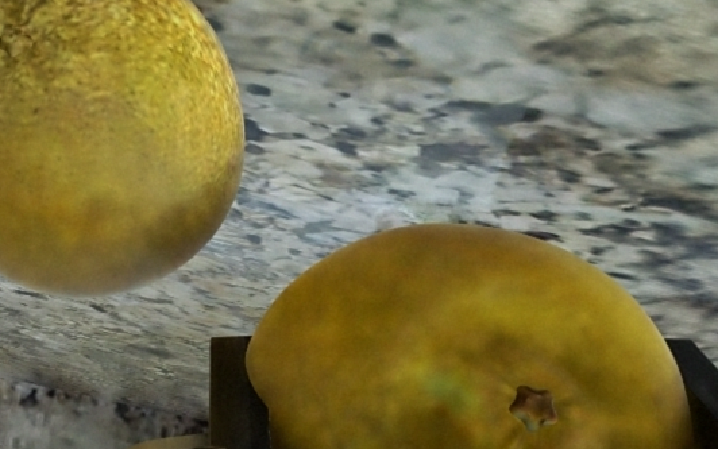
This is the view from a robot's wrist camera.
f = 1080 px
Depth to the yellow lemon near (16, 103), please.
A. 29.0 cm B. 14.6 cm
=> B
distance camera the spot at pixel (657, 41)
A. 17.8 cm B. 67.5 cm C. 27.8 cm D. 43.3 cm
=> A
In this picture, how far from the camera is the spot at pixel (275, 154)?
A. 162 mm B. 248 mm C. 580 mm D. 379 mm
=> B
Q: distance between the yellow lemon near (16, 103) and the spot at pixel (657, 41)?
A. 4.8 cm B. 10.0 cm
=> B
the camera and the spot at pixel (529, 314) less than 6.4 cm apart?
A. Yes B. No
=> B
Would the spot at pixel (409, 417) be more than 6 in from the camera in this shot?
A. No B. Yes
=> A
